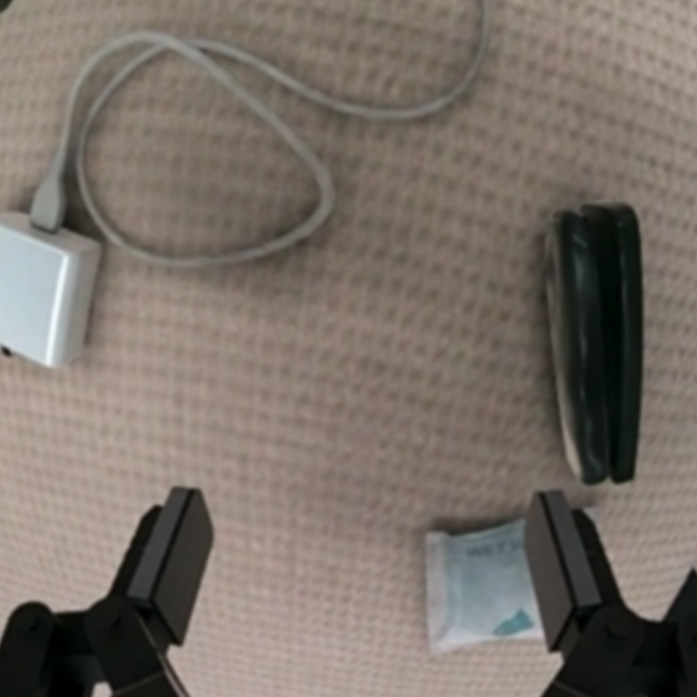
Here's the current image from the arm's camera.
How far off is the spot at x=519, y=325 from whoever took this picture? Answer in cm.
20.9 centimeters.
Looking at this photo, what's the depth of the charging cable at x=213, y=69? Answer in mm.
138 millimeters.
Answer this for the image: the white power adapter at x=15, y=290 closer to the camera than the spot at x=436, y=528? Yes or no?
Yes.
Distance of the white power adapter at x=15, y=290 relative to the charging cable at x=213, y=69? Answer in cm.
12.2 centimeters.
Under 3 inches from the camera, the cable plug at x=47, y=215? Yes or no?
No.
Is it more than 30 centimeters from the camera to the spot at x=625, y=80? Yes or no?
No.
